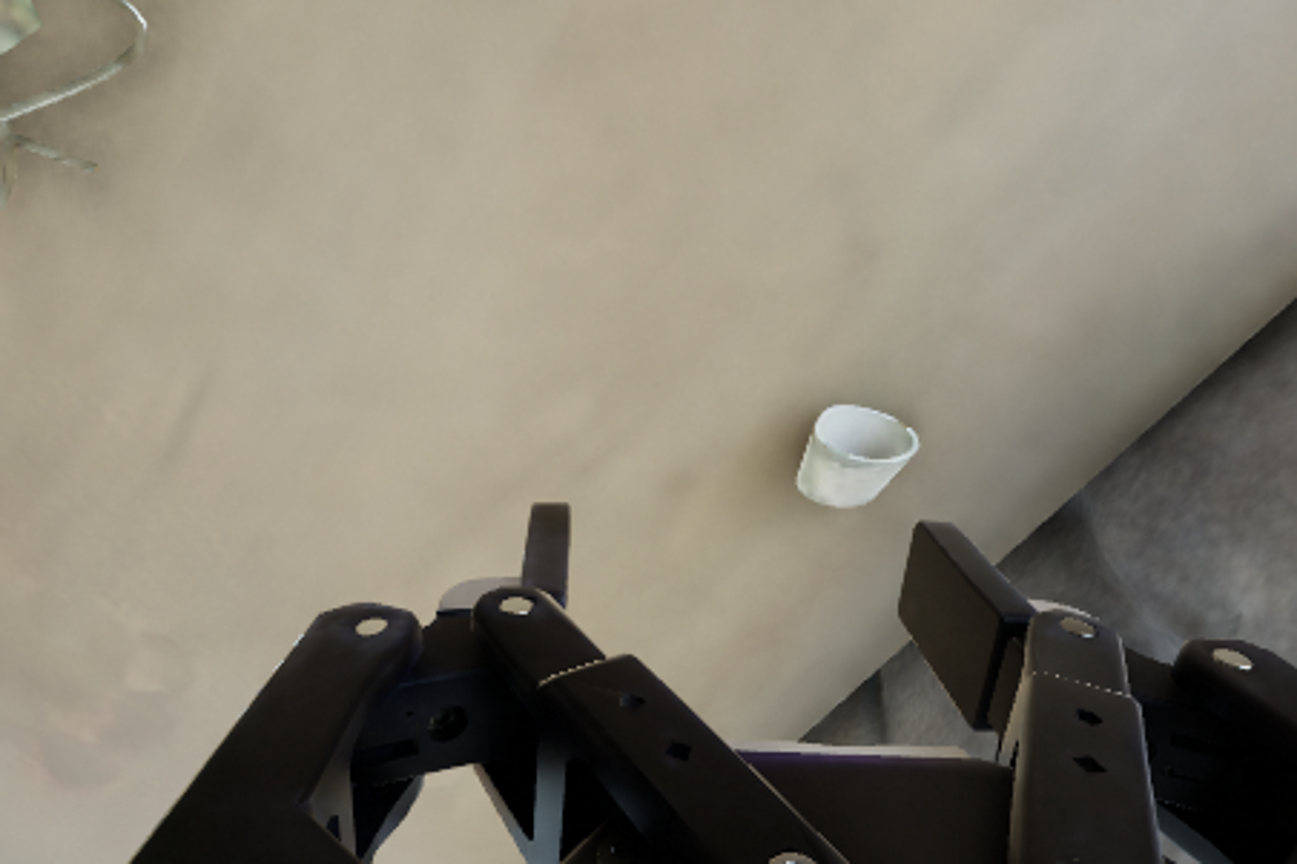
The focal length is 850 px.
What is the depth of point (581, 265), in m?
0.211
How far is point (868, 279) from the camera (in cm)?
21.1
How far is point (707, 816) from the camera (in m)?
0.076
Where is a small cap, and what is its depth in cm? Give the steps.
Position in the image: (833, 460)
Endpoints: (842, 507), (874, 410)
Span in pixels = sqrt((874 - 842)^2 + (507 - 410)^2) = 102 px
Actual span ≈ 2.8 cm
Distance from the camera = focal length * actual span / span in pixels = 850 * 2.8 / 102 = 23.3 cm
